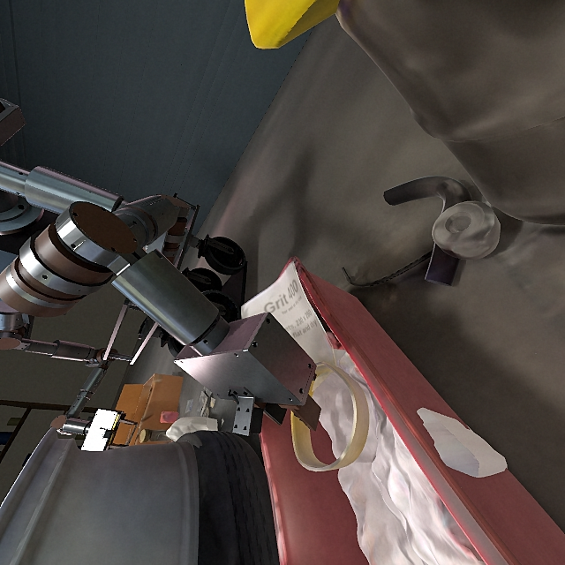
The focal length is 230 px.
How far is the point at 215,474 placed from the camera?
1.359 feet

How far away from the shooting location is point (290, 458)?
30.8 cm

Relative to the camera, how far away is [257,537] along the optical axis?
36.0 centimetres

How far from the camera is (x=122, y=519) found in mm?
332

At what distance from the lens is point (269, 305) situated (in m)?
0.42

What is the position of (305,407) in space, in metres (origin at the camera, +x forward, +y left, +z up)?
(0.269, -0.027, -0.144)

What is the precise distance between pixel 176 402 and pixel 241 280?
0.74 meters

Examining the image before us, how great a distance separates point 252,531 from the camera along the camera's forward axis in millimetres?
360

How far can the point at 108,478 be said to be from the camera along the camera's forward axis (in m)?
0.38

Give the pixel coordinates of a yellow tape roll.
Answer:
(358, 432)

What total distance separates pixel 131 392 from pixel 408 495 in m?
1.55

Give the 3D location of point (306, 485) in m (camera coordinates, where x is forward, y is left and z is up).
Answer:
(0.288, -0.030, -0.250)

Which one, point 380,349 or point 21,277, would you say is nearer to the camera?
point 21,277

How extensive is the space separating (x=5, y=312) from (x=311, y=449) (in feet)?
3.47

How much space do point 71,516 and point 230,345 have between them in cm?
36.9

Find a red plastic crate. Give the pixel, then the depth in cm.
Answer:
[494,524], 14.8 cm

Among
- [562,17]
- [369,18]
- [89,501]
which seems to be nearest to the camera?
[562,17]

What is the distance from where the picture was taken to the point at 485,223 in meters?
0.28

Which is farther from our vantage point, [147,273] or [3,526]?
[3,526]
